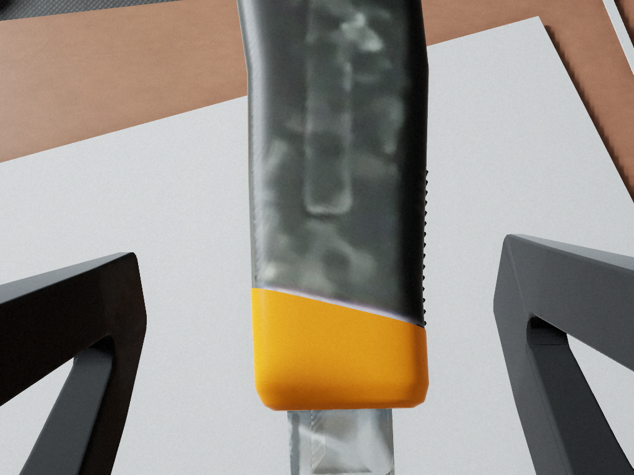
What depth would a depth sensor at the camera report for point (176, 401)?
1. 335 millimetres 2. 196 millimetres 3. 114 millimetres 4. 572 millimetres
2.

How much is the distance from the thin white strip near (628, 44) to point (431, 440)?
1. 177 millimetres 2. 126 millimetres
1.

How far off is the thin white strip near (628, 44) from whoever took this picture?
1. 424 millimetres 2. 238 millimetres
2.

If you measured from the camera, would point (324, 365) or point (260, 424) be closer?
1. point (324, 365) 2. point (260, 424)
1.

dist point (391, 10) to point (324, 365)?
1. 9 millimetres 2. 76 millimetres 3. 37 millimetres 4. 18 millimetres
2.

